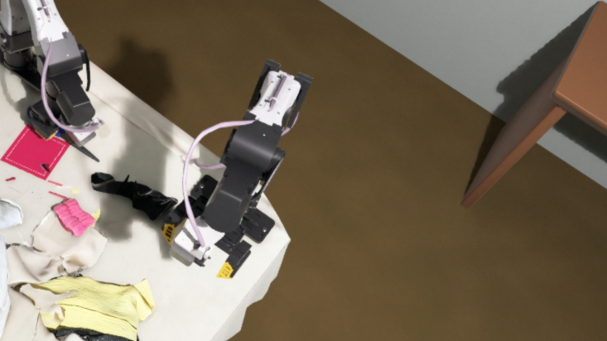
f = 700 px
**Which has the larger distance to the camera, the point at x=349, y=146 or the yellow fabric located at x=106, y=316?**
Measured from the camera, the farther of the point at x=349, y=146 and the yellow fabric located at x=106, y=316 is the point at x=349, y=146.

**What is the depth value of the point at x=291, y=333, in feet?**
The point at x=291, y=333 sits 7.5ft from the camera.

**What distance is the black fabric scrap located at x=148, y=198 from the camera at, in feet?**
From the viewpoint of this photo, the black fabric scrap located at x=148, y=198 is 5.0ft away.

